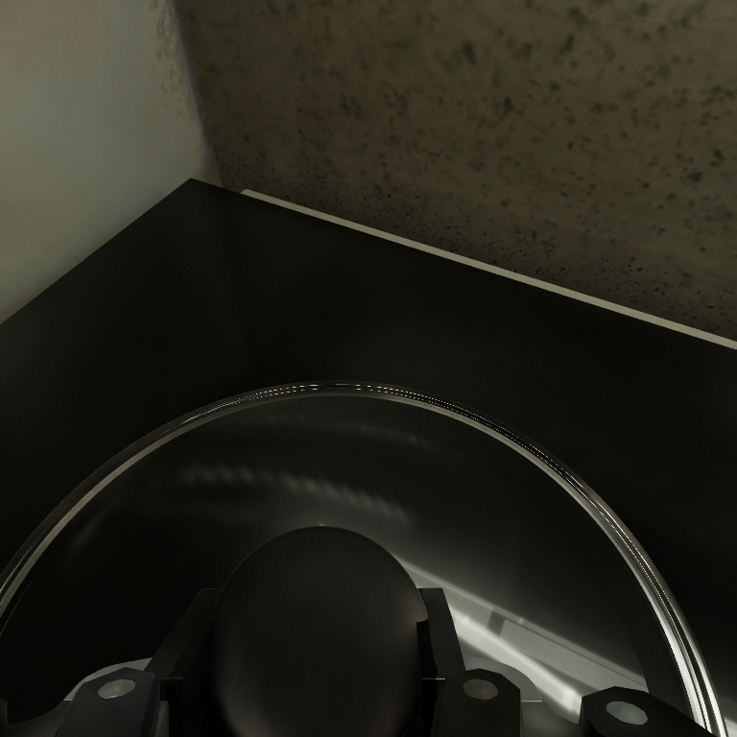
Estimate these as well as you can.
Looking through the camera, the spot at pixel <502, 46> is about 28.9 cm away.
Relative to the camera, the spot at pixel <80, 93> sits at a depth of 31.9 cm.
Of the spot at pixel <388, 67> and the spot at pixel <200, 595>, the camera is closer to the spot at pixel <200, 595>.
The camera is separated from the spot at pixel <706, 37> by 24.8 cm.
The front-to-back separation from the spot at pixel <480, 721> back to the spot at pixel <697, 580> is 13.2 cm.
The distance separating the spot at pixel <388, 67> and the spot at pixel <480, 721> is roughly 33.8 cm.
